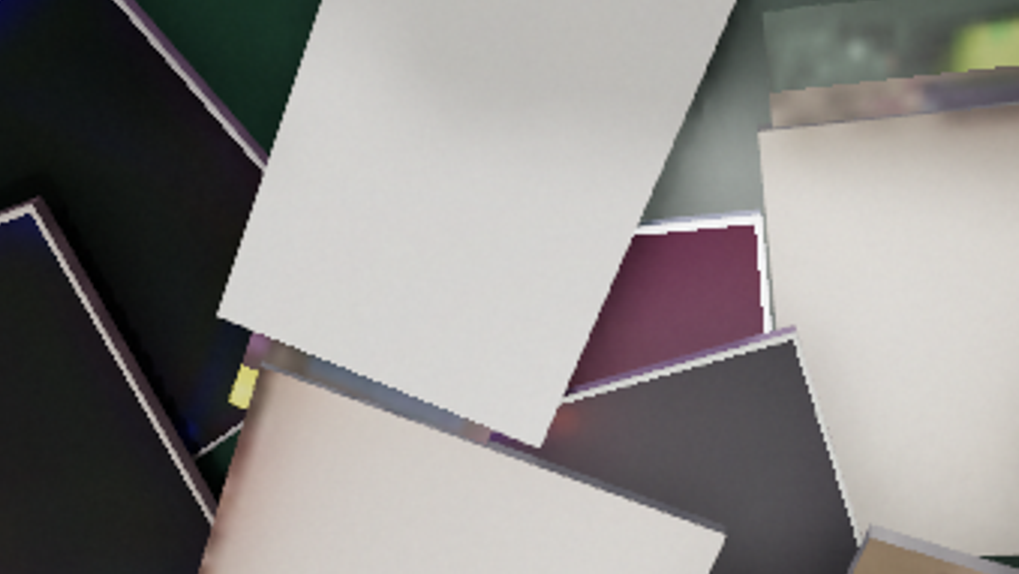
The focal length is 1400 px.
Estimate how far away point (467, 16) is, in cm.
16.1
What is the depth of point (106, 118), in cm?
17.8
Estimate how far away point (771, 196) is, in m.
0.166
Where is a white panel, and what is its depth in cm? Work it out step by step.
Position in the image: (392, 160)
Edges: (288, 105), (630, 242)
Size in the image = √((630 - 288)² + (242 - 105)²) = 368 px
Physical size ≈ 4.4 cm
Distance = focal length × physical size / size in the image = 1400 × 4.4 / 368 = 16.7 cm
